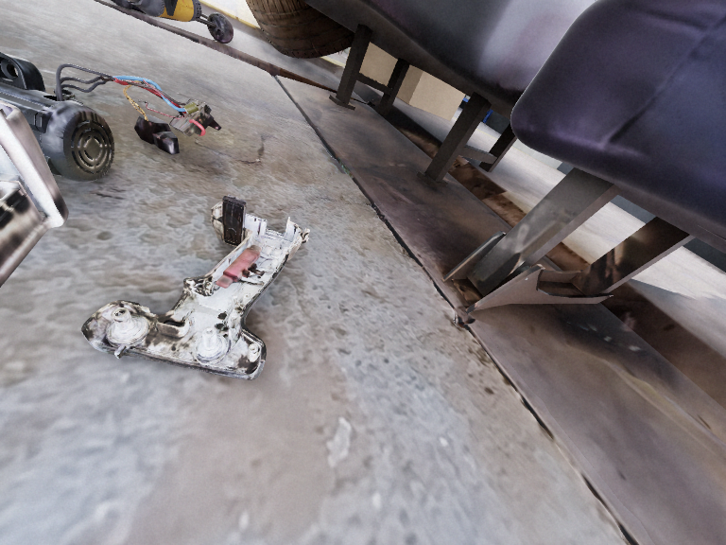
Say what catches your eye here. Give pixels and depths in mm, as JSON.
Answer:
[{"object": "purple-grey car seat", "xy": [615, 126], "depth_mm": 179}]

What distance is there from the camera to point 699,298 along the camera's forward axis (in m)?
0.629

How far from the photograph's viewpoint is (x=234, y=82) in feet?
2.001

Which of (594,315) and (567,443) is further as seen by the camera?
(594,315)

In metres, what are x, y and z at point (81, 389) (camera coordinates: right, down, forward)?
(-0.151, 0.063, 0.135)

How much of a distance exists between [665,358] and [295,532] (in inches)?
24.26

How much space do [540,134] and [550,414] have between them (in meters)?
0.272

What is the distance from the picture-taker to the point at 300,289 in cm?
24.4

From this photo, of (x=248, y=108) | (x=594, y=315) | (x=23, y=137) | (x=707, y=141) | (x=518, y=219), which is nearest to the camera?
(x=23, y=137)

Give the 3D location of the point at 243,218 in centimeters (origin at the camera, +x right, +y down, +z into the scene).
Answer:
(-10.5, -4.7, 22.1)

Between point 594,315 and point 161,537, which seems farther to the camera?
point 594,315

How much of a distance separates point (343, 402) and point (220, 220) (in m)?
0.183

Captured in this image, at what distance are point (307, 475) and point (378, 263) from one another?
226 mm

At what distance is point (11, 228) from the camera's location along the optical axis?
2.47 inches

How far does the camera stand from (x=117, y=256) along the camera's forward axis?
0.636 ft

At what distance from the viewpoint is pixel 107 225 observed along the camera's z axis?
0.209 metres

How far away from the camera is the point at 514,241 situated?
0.296 meters

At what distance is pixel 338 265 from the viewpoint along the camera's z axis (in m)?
0.291
